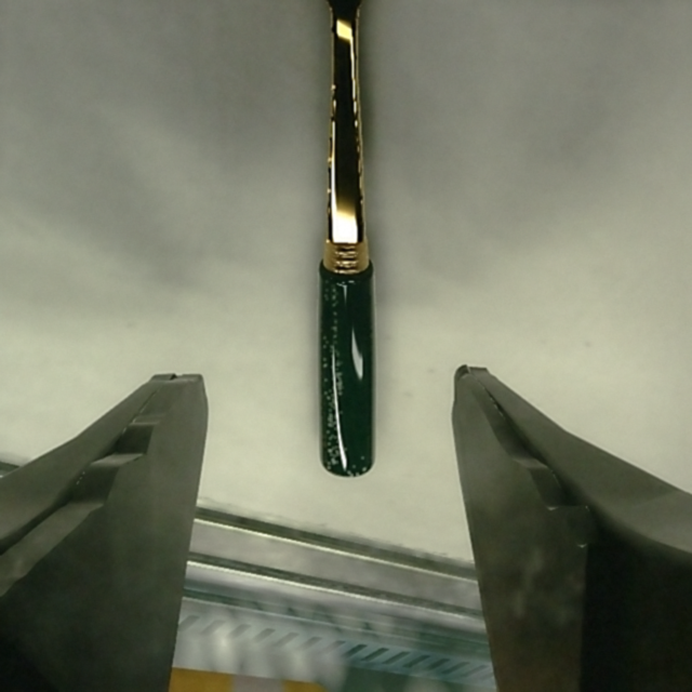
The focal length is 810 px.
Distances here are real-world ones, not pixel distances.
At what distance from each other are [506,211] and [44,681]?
110 mm

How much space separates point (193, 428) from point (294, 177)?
0.048 metres

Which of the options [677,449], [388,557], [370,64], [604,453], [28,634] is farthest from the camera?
[388,557]

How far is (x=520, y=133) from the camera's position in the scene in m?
0.137

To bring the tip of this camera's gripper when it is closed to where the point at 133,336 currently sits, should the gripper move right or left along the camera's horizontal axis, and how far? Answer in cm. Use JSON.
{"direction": "left", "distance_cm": 4.3}

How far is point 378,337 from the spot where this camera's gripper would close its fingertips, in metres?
0.035

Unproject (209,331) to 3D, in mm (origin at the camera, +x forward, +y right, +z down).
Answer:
(174, -30, -3)

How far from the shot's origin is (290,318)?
17.2 cm

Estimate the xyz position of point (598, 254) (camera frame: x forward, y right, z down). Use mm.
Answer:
(160, 50, -18)

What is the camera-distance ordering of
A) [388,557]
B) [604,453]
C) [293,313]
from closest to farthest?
[604,453] → [293,313] → [388,557]

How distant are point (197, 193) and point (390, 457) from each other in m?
0.100

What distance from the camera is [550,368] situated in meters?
0.188

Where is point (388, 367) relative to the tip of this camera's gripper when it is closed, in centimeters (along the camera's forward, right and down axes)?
(4.1, 1.3, 0.2)

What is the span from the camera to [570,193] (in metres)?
0.147

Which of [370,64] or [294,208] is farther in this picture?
[294,208]

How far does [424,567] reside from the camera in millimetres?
286

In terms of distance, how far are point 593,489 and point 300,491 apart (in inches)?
5.77

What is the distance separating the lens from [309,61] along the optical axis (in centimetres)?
12.5

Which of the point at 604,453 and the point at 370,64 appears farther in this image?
the point at 370,64

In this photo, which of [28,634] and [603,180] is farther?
[603,180]

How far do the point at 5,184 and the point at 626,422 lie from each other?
0.508ft

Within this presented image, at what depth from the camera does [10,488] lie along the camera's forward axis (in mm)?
92

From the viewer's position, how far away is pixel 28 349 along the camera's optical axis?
0.177 meters

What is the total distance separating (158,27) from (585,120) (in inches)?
2.78

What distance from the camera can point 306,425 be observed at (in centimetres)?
20.3

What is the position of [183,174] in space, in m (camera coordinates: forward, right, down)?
(0.141, -0.029, -0.030)

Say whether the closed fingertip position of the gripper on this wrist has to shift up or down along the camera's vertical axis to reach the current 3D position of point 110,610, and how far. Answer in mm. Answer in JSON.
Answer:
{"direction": "down", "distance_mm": 28}
